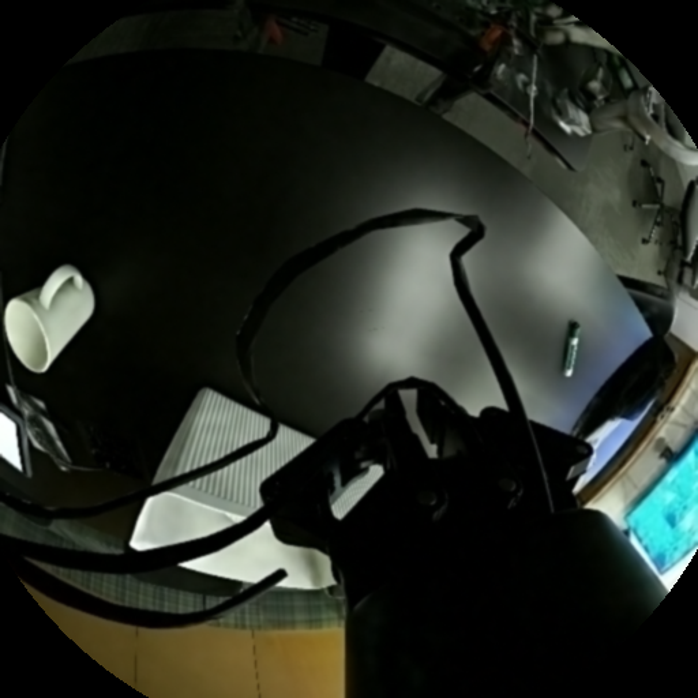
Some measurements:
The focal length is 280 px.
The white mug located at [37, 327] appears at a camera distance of 17 centimeters.
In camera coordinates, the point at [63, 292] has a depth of 18 centimeters.
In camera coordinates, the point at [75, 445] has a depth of 34 centimeters.
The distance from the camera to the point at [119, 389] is 30 centimeters.
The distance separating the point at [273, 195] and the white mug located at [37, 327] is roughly 32 centimeters.
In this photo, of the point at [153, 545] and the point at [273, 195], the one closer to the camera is the point at [273, 195].
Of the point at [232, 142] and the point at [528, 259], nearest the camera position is the point at [232, 142].
